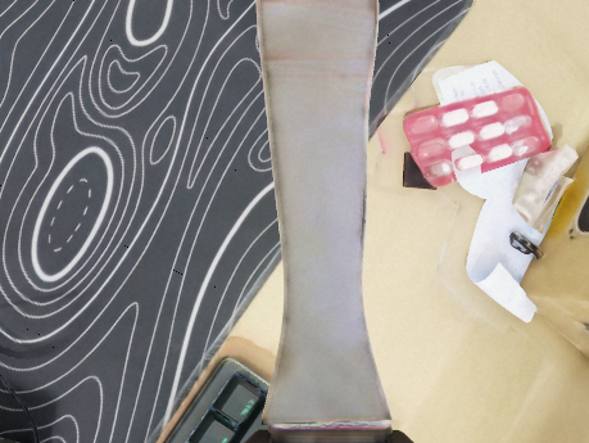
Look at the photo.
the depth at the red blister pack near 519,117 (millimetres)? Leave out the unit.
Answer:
421
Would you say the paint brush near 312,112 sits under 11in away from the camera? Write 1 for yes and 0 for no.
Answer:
1
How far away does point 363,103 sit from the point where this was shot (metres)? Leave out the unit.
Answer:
0.110
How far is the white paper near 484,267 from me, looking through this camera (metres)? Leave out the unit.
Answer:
0.410
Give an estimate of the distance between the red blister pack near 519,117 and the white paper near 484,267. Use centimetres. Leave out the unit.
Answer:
10.9
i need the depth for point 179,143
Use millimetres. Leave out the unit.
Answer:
355
